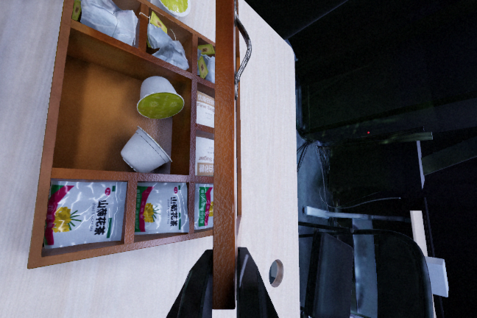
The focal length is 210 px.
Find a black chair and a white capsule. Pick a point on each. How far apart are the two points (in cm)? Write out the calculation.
Black chair: pixel (408, 293), depth ≈ 65.8 cm
White capsule: pixel (152, 107), depth ≈ 24.0 cm
Difference across the image ≈ 79.5 cm
Depth difference = 65.8 - 24.0 = 41.8 cm
Straight-line distance = √(difference across the image² + depth difference²) = √(79.5² + 41.8²) = 89.8 cm
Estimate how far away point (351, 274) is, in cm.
116.5
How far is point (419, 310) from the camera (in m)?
0.619
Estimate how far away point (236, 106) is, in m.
0.285
